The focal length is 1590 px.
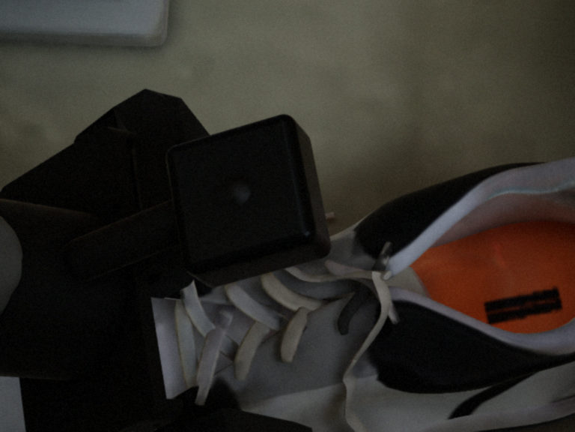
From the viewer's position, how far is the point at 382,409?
0.659 m

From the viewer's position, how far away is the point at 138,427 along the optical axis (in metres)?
0.511

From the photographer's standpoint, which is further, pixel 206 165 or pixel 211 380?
pixel 211 380

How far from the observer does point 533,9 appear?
30.15 inches

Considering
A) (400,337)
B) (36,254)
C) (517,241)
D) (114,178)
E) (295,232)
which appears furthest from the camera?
(517,241)

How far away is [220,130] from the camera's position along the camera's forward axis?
0.748 m

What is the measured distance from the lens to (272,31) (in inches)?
30.06

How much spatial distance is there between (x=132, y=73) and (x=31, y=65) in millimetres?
49

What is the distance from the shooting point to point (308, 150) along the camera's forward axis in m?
0.484

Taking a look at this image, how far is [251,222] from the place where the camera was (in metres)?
0.469

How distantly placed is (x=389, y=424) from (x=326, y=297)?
0.240ft

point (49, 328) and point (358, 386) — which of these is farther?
point (358, 386)

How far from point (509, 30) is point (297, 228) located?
0.329 meters

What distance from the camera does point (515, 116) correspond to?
74.8 cm

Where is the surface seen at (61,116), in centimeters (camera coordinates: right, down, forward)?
(-10.6, -4.7, 75.1)

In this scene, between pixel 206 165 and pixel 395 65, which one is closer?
pixel 206 165

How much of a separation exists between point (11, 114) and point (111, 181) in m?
0.235

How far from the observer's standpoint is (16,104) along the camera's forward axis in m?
0.753

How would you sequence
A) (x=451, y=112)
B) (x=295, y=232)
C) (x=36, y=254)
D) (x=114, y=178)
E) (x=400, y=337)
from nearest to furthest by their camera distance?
(x=295, y=232) → (x=36, y=254) → (x=114, y=178) → (x=400, y=337) → (x=451, y=112)

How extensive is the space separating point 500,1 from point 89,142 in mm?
294

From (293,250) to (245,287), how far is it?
175 mm

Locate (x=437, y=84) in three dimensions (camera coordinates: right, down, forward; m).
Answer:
(0.071, -0.062, 0.754)

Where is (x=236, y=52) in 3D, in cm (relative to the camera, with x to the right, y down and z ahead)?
(-2.4, -7.8, 76.0)
